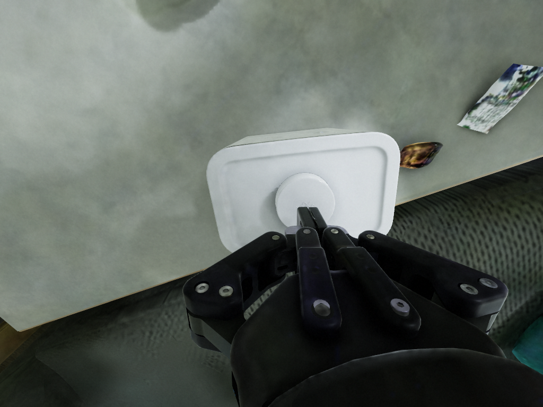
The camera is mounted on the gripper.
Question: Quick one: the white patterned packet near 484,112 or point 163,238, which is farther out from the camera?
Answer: point 163,238

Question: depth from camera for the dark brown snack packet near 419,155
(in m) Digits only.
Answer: 0.30

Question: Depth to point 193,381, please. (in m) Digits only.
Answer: 0.64

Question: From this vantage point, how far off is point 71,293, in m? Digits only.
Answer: 0.44

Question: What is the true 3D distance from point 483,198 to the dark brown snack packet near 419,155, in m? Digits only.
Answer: 0.25

